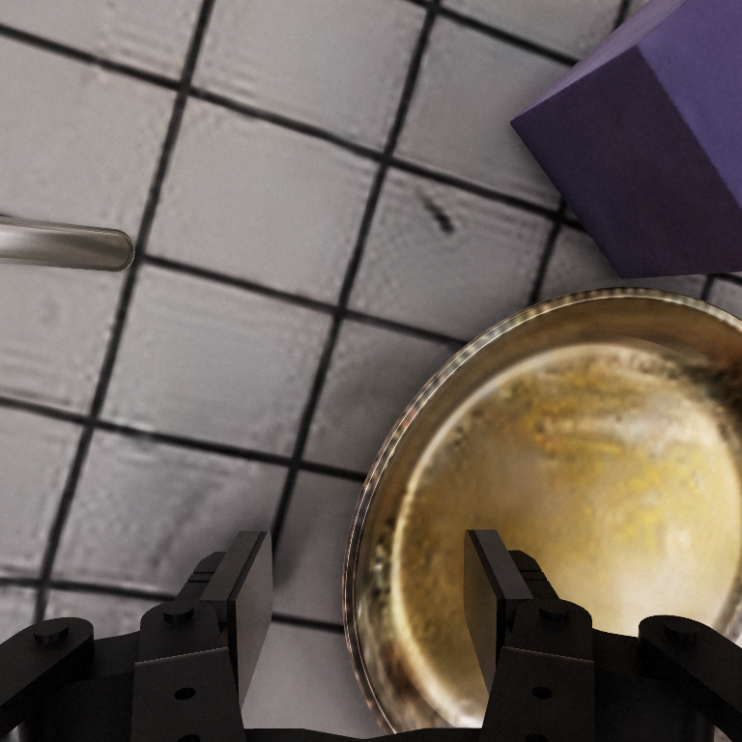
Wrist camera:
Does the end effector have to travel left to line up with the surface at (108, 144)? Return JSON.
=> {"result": true}
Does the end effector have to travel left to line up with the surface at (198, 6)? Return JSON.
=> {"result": true}
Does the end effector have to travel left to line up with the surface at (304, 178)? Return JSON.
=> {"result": true}
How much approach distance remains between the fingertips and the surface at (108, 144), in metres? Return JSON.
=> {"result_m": 0.007}
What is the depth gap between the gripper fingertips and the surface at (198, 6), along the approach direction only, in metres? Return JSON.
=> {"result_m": 0.013}
